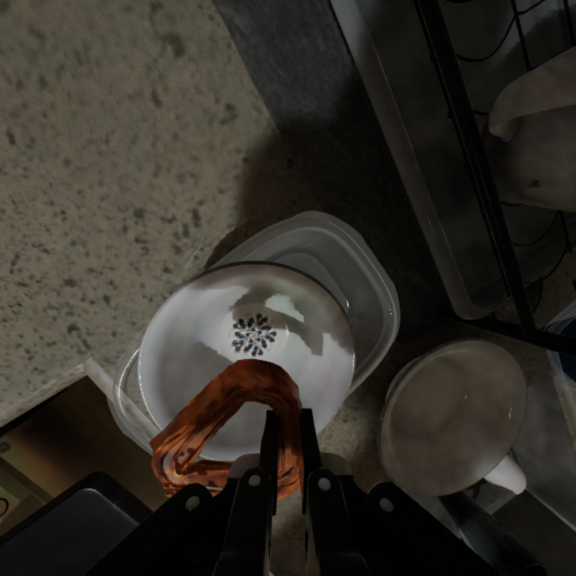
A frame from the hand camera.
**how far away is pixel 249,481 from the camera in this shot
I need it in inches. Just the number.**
3.0

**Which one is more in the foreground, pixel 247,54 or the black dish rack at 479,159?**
black dish rack at 479,159

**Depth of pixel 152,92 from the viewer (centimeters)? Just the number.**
17.5

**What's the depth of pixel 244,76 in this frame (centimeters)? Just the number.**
18.5

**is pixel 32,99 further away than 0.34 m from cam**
no

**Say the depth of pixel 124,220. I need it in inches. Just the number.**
7.3

